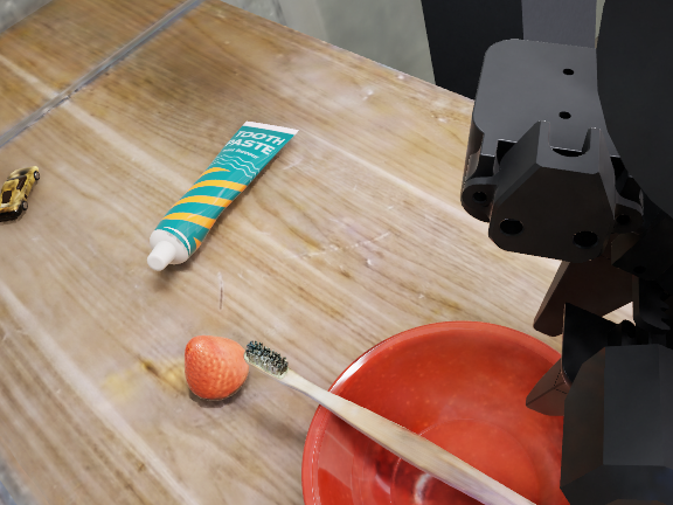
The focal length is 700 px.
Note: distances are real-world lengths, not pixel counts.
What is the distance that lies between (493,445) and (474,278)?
5.07 inches

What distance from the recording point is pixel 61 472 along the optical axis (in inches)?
18.95

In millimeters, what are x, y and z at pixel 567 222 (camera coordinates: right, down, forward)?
(56, -7, 169)

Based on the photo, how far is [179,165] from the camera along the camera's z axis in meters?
0.662

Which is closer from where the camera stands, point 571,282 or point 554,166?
point 554,166

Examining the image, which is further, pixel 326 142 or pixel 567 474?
pixel 326 142

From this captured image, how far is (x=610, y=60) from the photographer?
113 mm

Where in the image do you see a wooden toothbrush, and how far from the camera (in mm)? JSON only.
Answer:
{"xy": [422, 455], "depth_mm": 381}

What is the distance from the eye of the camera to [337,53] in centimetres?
71.3

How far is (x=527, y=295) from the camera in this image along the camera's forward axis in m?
0.477

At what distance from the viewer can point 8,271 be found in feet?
2.055

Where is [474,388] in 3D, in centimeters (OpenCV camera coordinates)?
(8.4, 8.3, 42.4)

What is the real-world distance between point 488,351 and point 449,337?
0.024 meters

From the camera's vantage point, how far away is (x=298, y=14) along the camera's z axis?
1.237 meters

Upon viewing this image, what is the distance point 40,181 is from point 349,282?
14.26 inches

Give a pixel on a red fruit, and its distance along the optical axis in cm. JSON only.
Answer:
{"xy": [203, 357], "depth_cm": 45.6}

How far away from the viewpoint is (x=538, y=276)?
1.591ft

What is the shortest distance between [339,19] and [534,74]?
3.847ft

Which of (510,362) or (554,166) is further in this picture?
(510,362)
